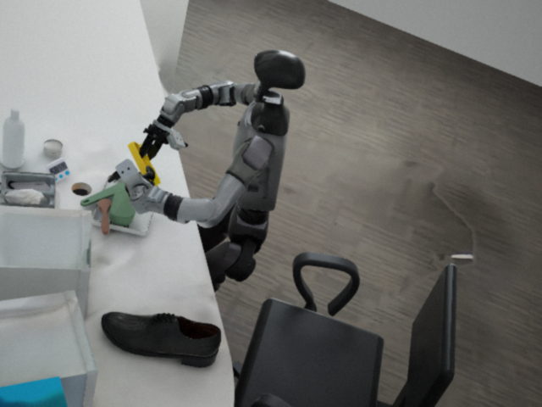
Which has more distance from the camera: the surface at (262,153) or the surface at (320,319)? the surface at (320,319)
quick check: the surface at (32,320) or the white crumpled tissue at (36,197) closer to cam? the surface at (32,320)
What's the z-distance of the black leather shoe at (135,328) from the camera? around 1.83 metres
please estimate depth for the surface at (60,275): around 1.77 metres
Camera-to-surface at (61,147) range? around 2.31 metres
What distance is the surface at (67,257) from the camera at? around 1.78 metres
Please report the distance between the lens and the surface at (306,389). around 2.28 metres
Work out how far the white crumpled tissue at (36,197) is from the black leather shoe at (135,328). around 0.51 metres
